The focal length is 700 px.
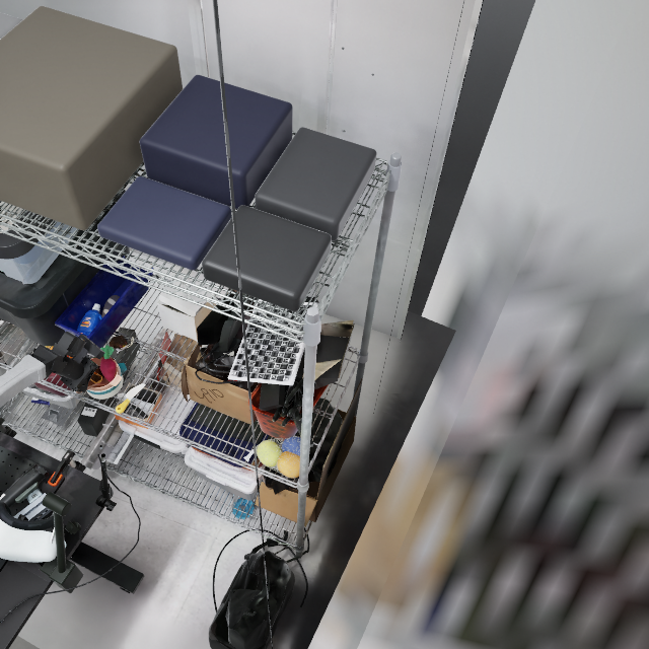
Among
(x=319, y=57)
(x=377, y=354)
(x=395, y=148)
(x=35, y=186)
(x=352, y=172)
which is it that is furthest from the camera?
(x=377, y=354)

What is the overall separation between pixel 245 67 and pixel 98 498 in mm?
1479

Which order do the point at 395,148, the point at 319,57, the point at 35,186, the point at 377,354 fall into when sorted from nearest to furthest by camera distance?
the point at 35,186 → the point at 319,57 → the point at 395,148 → the point at 377,354

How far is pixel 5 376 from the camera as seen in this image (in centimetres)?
183.5

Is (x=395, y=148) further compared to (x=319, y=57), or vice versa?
(x=395, y=148)

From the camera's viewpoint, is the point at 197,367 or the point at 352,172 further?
the point at 197,367

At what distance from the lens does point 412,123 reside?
2.345 m

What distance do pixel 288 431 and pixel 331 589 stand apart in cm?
90.5

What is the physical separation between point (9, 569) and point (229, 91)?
1394 mm

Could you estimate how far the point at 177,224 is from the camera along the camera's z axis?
1.519m

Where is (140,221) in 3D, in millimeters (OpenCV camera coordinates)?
(-397, -222, 1519)

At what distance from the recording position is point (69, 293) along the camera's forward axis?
2.292m

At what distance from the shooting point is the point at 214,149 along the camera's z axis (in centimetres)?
154.1

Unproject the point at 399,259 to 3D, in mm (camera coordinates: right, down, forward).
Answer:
(307, -269, 2898)

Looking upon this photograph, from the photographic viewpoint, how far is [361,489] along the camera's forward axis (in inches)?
114.20

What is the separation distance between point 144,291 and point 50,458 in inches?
26.37

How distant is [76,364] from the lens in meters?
2.050

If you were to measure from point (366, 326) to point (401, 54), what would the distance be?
84.4 cm

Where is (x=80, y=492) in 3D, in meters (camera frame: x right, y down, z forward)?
(-0.709, 0.488, 2.048)

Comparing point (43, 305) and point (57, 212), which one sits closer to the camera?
point (57, 212)

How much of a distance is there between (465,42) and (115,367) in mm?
1455

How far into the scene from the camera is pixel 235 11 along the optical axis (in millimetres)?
2248

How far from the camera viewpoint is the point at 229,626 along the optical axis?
2237 mm
